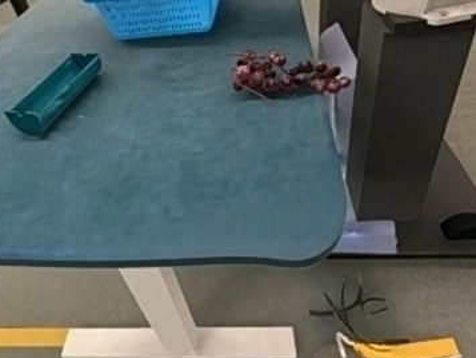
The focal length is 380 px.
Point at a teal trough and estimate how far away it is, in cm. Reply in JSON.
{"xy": [38, 118], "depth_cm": 51.6}
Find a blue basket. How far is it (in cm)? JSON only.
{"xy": [147, 24], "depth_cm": 71.2}
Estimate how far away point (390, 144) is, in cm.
76.2
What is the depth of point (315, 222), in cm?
35.8
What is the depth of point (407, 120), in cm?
72.1
